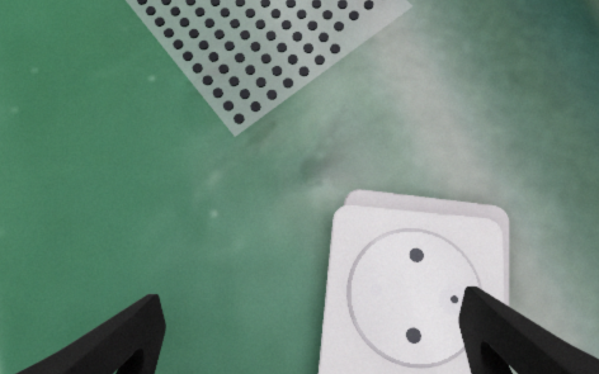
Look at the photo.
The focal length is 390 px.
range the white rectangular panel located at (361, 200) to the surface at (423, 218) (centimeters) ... 2.8
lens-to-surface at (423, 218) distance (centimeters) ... 16.5
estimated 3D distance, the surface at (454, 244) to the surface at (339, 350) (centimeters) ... 6.5
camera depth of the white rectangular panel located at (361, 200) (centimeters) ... 17.3
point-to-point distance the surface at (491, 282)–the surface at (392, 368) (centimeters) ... 5.3
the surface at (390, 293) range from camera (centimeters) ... 15.7
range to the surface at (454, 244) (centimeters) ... 16.1
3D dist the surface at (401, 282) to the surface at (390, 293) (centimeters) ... 0.7
